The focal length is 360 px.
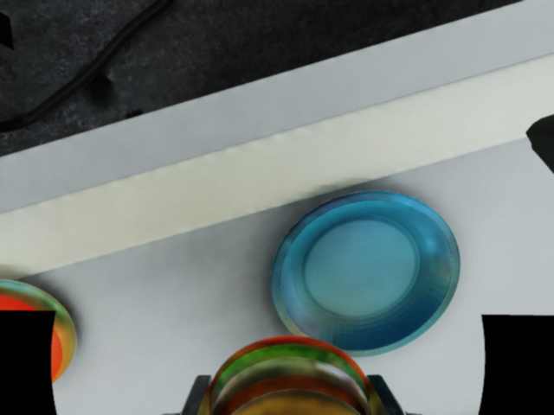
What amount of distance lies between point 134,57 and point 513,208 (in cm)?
93.8

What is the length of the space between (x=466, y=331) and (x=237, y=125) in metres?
0.181

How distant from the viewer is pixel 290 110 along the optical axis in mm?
180

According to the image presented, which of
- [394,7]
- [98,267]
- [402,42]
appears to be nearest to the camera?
[402,42]

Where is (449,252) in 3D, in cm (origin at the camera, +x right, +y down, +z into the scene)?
(8.9, 2.3, 18.5)

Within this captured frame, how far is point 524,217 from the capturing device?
0.198 metres

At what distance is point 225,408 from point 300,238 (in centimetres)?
8.4

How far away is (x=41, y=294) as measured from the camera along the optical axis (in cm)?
19.1

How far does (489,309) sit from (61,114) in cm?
103.9

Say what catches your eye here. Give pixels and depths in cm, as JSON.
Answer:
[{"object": "blue saucer", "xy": [402, 264], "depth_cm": 19.9}]

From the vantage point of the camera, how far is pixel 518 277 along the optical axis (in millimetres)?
207

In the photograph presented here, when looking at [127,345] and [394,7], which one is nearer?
[127,345]

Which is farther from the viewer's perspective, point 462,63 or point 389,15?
point 389,15

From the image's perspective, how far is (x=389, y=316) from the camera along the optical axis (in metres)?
0.205

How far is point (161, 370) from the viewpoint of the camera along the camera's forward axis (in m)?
0.216

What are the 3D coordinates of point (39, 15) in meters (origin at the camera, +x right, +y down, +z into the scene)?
(-0.580, -0.470, 0.871)

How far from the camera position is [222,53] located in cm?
90.3

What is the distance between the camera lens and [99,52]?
89.5cm
